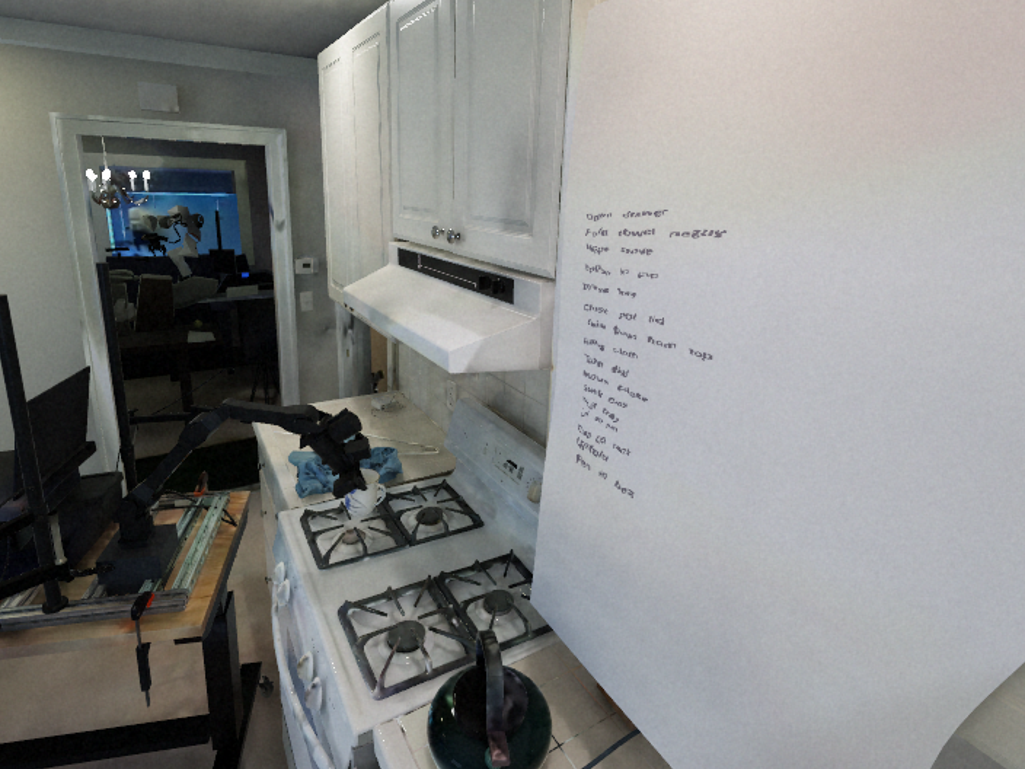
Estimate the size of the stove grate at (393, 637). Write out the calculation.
Physical size ≈ 22.3 cm
Edge pixels: (353, 654), (454, 613)
Size in the image = √((454 - 353)² + (654 - 613)²) = 109 px
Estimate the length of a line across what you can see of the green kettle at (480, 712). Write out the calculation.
Physical size ≈ 19.9 cm
Edge pixels: (441, 686), (546, 757)
Size in the image = √((546 - 441)² + (757 - 686)²) = 127 px
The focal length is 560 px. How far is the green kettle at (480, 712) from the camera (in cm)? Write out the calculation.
Distance from the camera = focal length · physical size / size in the image = 560 · 19.9 / 127 = 87.7 cm
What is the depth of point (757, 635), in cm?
60.8
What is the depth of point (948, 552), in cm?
45.4
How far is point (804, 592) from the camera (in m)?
0.56
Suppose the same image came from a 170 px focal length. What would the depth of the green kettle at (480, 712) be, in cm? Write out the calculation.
Distance from the camera = focal length · physical size / size in the image = 170 · 19.9 / 127 = 26.6 cm
